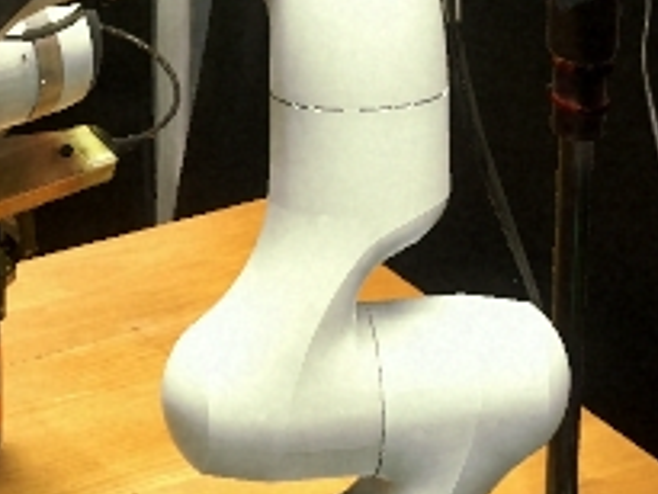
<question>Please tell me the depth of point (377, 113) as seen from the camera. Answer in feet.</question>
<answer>Around 11.4 feet.</answer>
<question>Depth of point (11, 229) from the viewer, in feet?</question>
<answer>Around 13.4 feet.</answer>
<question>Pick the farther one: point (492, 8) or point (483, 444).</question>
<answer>Point (492, 8).</answer>
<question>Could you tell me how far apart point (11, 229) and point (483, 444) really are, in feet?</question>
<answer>Around 2.1 feet.</answer>
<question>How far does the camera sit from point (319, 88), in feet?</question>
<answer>Around 11.4 feet.</answer>
